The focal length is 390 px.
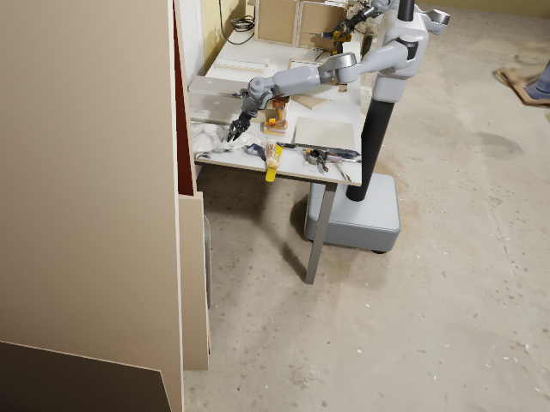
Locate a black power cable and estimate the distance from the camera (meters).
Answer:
[236, 27], 2.841 meters

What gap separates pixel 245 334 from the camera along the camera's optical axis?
212.6cm

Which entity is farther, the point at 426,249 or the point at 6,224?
the point at 426,249

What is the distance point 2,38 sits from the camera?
69.4 centimetres

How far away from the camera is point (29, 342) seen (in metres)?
1.32

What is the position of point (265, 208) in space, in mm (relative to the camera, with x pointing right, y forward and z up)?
(-65, 2836, -15)

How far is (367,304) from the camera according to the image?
7.603ft

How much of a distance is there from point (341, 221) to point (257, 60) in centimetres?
113.9

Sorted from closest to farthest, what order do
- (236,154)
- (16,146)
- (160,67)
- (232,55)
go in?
(160,67)
(16,146)
(236,154)
(232,55)

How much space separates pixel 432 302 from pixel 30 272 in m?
2.09

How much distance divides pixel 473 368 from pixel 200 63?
8.033ft

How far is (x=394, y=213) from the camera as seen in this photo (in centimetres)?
252.1

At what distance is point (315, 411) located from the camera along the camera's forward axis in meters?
1.87

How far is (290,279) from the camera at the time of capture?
240.5cm

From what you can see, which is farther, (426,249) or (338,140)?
(426,249)

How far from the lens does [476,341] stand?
2193 mm

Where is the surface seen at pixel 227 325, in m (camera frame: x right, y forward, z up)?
(-0.261, 2.155, -0.655)

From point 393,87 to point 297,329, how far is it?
1.37 meters
